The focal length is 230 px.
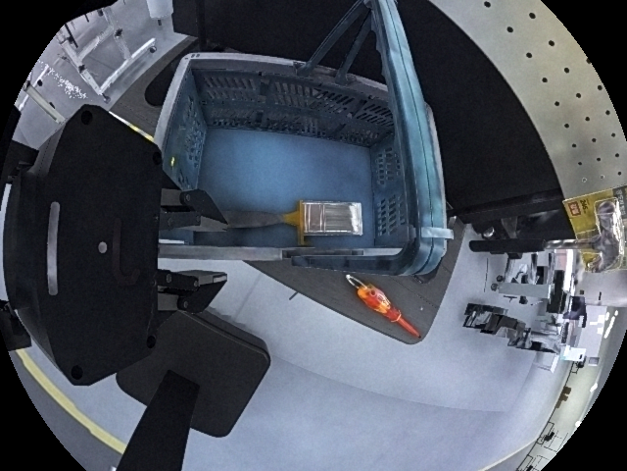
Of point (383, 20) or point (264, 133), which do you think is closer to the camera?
point (383, 20)

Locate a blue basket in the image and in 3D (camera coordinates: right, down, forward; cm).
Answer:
(252,176), at (-8.9, -8.6, 31.1)

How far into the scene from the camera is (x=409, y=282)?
0.387 metres

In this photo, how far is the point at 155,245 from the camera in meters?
0.069

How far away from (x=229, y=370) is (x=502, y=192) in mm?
996

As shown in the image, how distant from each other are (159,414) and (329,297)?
0.655 m

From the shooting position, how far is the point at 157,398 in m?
0.462

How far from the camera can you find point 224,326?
2.602ft

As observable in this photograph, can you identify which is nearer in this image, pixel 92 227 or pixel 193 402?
pixel 92 227

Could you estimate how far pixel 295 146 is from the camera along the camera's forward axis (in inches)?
13.12

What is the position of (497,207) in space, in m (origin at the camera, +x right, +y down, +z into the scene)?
(0.313, -0.048, 0.293)

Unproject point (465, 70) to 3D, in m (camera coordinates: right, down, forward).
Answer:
(0.188, -0.204, 0.179)

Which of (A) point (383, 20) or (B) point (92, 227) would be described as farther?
(A) point (383, 20)

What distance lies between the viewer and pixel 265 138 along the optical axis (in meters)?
0.320

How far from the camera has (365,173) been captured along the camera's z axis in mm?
368

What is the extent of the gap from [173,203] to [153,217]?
0.117 ft

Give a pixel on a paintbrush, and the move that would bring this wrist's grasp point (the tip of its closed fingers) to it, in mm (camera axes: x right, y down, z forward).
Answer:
[311,220], offset (74, -33, 160)

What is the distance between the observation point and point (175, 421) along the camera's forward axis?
42.3 cm

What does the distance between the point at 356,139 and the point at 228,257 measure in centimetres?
29.9
